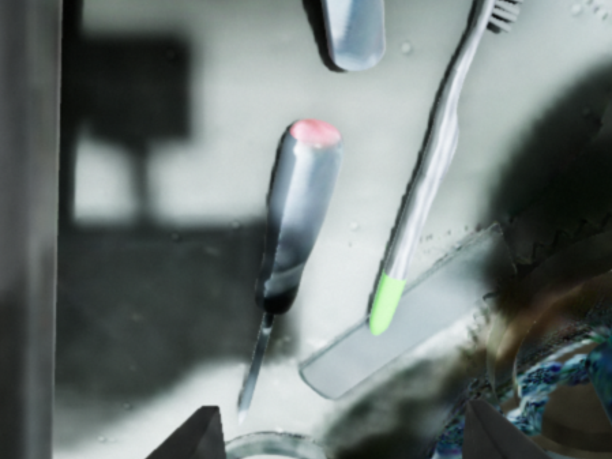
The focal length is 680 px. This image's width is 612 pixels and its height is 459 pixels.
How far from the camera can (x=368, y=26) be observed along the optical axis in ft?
0.784

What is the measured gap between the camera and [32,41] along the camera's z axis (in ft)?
0.606

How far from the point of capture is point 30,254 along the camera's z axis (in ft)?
0.703

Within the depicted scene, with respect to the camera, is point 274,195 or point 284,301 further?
point 284,301

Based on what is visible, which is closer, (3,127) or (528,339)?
(3,127)

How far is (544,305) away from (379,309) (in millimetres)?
76

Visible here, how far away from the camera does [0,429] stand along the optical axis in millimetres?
231

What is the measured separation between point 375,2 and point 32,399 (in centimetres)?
18.2

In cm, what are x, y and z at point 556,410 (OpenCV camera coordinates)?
(13.4, 9.7, 35.2)

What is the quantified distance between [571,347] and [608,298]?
3.2 cm

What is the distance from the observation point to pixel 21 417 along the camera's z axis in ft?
0.783

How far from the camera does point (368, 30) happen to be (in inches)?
9.47

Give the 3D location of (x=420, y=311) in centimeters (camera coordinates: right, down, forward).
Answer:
(5.7, 4.0, 33.2)

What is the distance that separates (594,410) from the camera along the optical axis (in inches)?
13.81

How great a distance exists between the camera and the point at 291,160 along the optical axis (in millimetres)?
277

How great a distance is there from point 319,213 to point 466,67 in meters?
0.083
